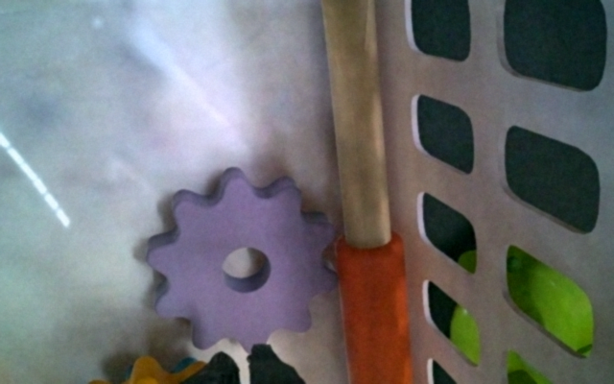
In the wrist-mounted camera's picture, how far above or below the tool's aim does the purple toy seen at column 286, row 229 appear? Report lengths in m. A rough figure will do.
I'd say 0.02m up.

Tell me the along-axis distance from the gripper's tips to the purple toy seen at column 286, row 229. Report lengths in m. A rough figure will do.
0.03m.

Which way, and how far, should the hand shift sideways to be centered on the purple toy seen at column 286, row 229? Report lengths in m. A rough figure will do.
Should be 0.01m right.

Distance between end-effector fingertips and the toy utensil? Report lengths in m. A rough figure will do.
Around 0.04m to the toy utensil.

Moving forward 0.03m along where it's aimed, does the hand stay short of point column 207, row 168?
Yes.

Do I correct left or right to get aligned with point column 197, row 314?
Pretty sure it's left.

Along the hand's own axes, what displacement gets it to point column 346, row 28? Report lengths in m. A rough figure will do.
It needs 0.02m right, 0.07m up and 0.04m forward.

